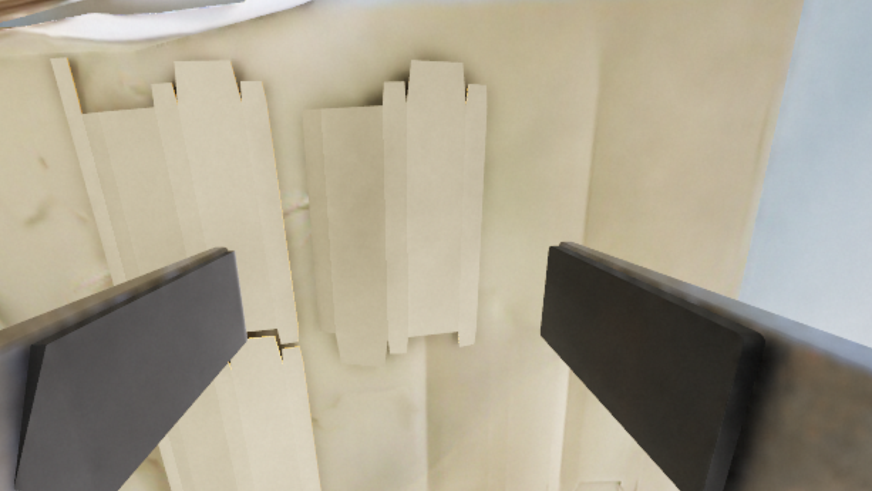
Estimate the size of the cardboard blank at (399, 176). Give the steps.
Real size ≈ 11.6 cm
Edge pixels: (392, 81), (412, 337)
Size in the image = sqrt((412 - 392)^2 + (337 - 81)^2) = 257 px
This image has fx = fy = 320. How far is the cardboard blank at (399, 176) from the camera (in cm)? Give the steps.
Depth = focal length * real size / size in the image = 320 * 11.6 / 257 = 14.4 cm
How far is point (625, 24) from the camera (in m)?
0.136
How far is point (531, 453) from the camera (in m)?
0.187
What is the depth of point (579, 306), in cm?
7.5
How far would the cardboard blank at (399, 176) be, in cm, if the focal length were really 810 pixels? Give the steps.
Depth = focal length * real size / size in the image = 810 * 11.6 / 257 = 36.6 cm
